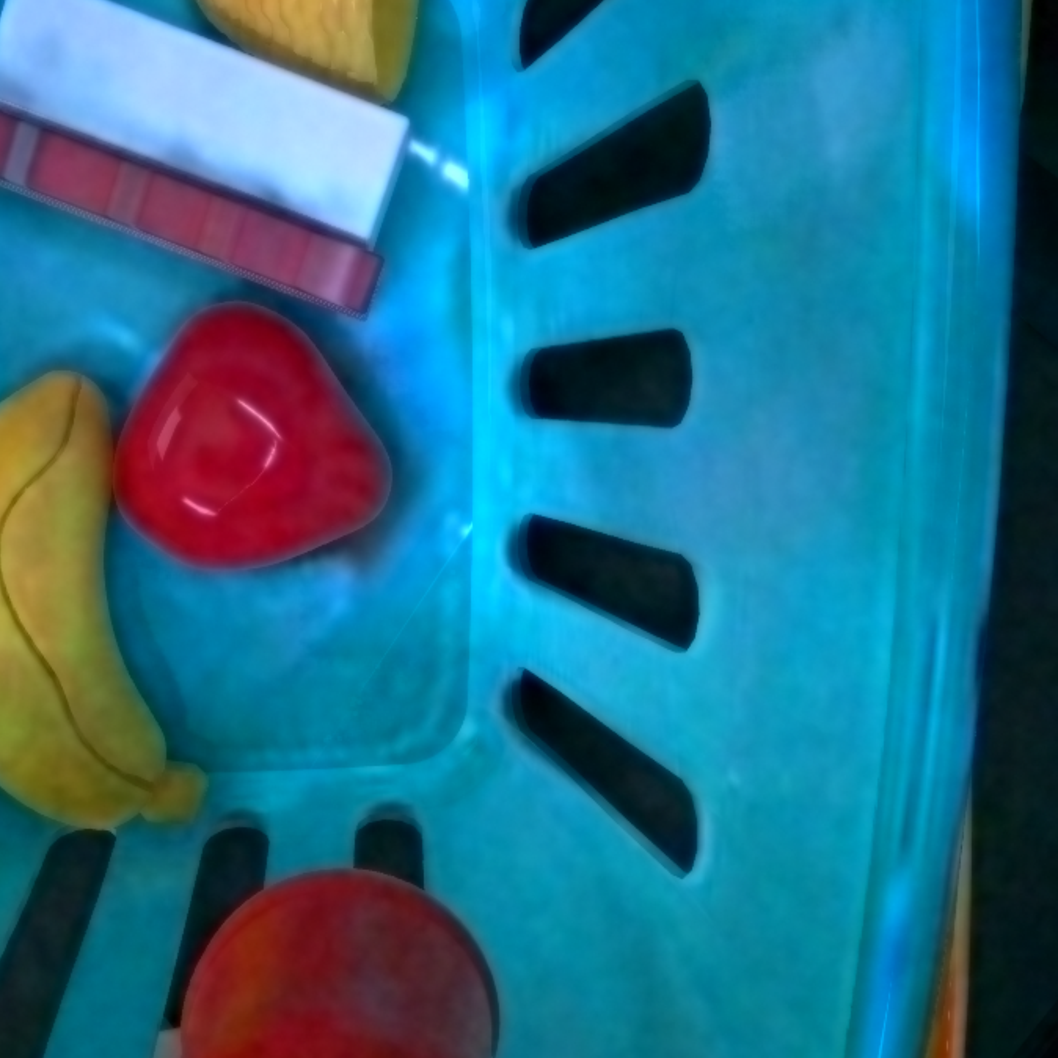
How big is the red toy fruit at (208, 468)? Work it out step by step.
Physical size ~ 4.9 cm
Opposite edges: (127, 524), (337, 380)
Size in the image = sqrt((337 - 127)**2 + (524 - 380)**2) = 255 px
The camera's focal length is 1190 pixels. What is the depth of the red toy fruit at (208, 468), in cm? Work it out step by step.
Distance from the camera = focal length * physical size / size in the image = 1190 * 4.9 / 255 = 22.9 cm
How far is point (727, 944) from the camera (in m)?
0.158
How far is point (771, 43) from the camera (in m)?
0.138
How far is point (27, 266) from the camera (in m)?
0.233
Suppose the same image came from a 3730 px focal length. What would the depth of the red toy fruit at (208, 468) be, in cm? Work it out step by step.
Distance from the camera = focal length * physical size / size in the image = 3730 * 4.9 / 255 = 71.7 cm
